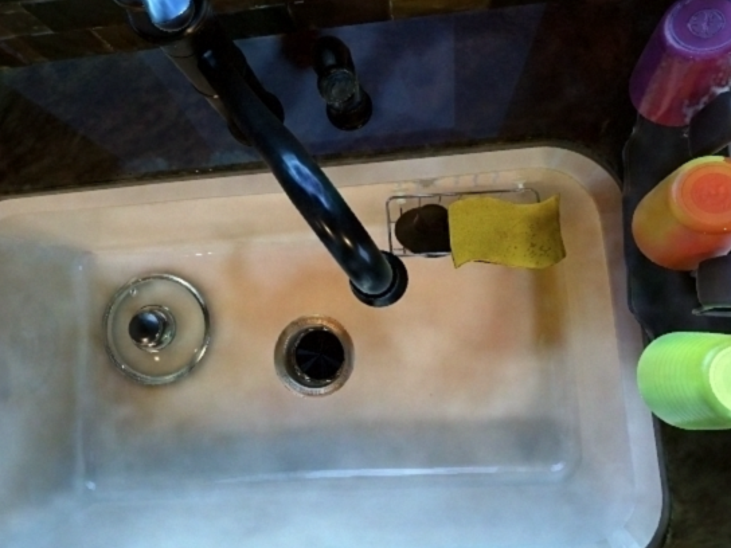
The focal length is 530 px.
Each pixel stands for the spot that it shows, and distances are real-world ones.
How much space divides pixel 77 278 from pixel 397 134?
1.705 ft

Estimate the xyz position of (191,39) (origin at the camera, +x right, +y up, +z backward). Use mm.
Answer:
(-119, 160, -357)

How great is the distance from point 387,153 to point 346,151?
1.67 inches

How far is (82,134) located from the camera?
56.5 centimetres

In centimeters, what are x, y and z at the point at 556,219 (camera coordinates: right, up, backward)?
(20.3, 5.8, -55.8)

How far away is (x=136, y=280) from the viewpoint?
74.5cm

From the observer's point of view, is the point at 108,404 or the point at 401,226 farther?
the point at 108,404

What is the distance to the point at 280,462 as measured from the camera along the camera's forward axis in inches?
28.55

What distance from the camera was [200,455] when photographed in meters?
0.733

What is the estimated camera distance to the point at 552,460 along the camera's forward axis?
0.680 m

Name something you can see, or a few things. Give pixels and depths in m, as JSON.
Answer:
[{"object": "purple cup", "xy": [675, 87], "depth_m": 0.395}, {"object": "glass pot lid", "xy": [159, 348], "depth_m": 0.727}, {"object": "yellow sponge", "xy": [501, 224], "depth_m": 0.563}, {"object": "faucet spout", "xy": [320, 202], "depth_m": 0.255}, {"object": "sink side sprayer", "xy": [350, 106], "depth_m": 0.503}, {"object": "yellow green cup", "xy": [707, 392], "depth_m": 0.345}]

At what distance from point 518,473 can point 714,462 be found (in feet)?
0.827

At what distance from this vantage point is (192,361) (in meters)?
0.736

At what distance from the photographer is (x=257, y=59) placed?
0.553m

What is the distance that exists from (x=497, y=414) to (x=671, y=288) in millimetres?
303

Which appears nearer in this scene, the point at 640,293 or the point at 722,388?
the point at 722,388

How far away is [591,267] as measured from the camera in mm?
586

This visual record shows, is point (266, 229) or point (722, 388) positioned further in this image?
point (266, 229)
